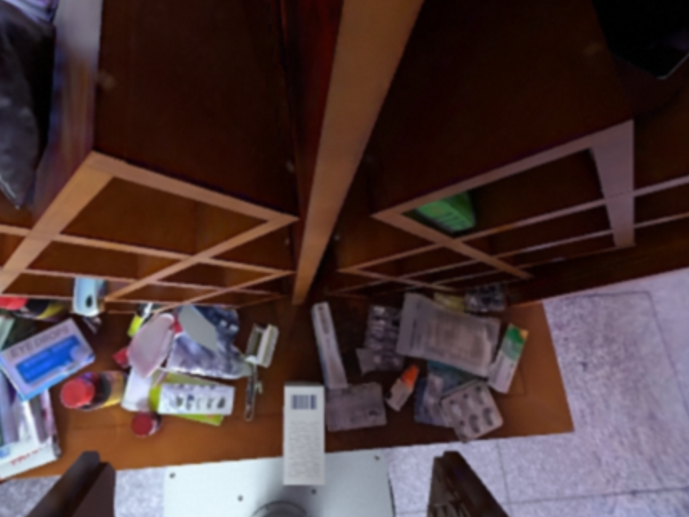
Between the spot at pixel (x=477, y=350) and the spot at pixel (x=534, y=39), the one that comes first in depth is the spot at pixel (x=534, y=39).
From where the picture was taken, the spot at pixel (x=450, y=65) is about 183 millimetres away.
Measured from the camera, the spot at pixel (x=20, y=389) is 339 millimetres away.
